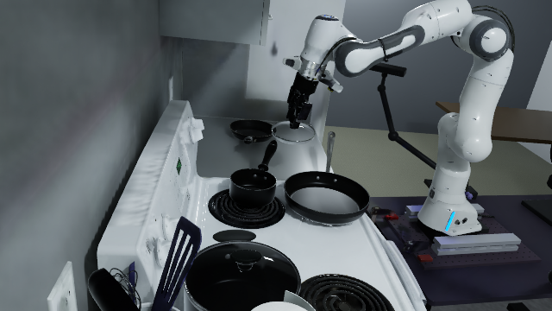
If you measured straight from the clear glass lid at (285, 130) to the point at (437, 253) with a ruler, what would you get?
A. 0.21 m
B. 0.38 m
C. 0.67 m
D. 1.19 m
C

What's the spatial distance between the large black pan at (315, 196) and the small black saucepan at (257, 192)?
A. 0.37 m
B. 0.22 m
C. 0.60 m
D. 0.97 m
B

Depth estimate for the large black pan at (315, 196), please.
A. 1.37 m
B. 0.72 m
A

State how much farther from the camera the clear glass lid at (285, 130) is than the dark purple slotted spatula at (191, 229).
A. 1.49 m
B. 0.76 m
B

